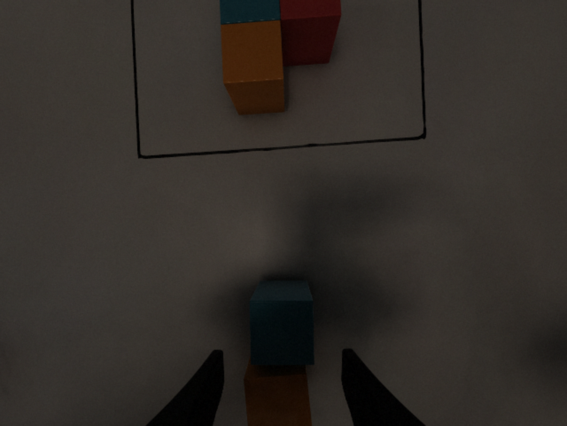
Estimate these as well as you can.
I'd like the distance from the camera to the blue block at (279, 313). Reply in plain English.
Roughly 121mm.

Width across the blue block at (279, 313), please. Reply in plain English.
Close to 40mm.

